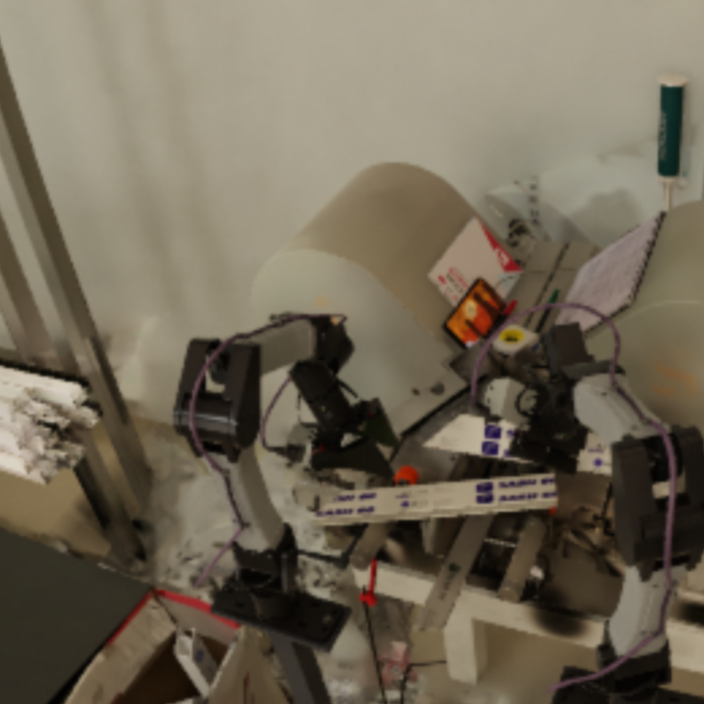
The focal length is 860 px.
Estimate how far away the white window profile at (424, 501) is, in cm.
136.3
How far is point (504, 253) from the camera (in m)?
1.584
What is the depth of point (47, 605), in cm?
235.7
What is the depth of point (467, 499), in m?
1.334
